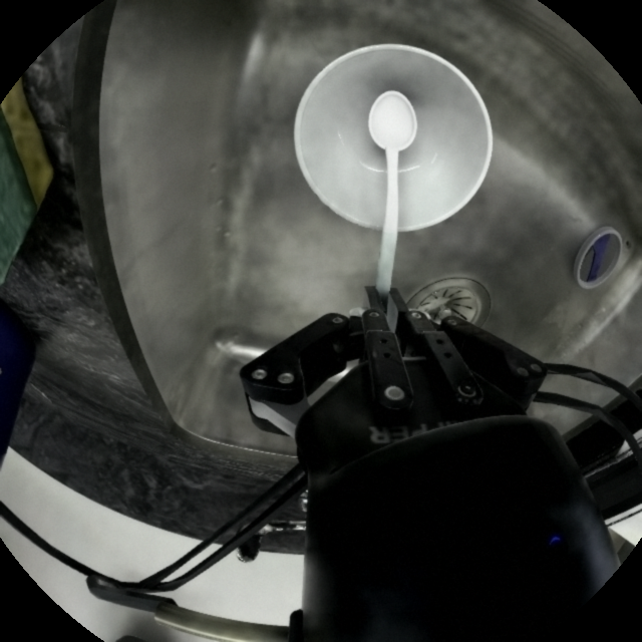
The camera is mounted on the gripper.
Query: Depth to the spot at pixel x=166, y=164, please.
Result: 10.6cm
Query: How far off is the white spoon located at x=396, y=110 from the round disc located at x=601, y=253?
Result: 30.0cm
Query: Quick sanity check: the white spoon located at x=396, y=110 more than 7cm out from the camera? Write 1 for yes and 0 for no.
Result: 1
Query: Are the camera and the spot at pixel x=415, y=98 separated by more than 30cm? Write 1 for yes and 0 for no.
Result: 0
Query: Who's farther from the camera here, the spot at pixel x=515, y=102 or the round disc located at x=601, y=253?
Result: the round disc located at x=601, y=253
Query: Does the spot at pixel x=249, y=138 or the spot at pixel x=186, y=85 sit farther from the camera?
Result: the spot at pixel x=249, y=138
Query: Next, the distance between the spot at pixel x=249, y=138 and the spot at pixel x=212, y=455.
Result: 29.5cm
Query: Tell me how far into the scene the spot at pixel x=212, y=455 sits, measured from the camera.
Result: 24.1cm
